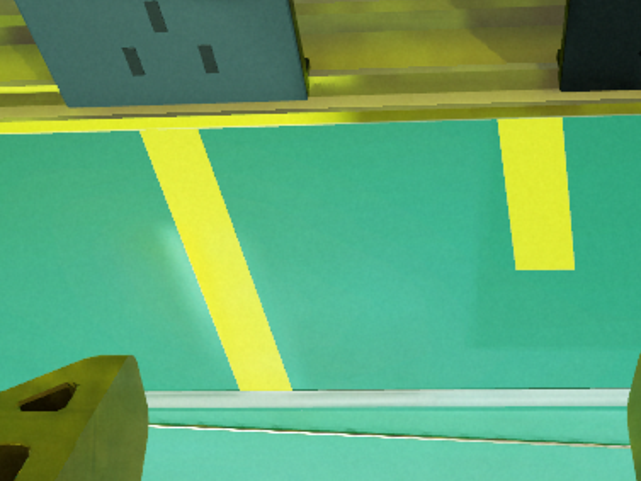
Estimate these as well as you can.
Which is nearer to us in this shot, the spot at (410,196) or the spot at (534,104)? The spot at (534,104).
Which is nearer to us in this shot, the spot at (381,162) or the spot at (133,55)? The spot at (133,55).
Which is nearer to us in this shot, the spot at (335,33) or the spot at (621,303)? The spot at (335,33).
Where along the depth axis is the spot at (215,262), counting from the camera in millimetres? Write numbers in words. Three hundred thirteen millimetres.
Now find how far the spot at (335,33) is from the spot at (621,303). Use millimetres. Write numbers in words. One hundred seventy-four millimetres.
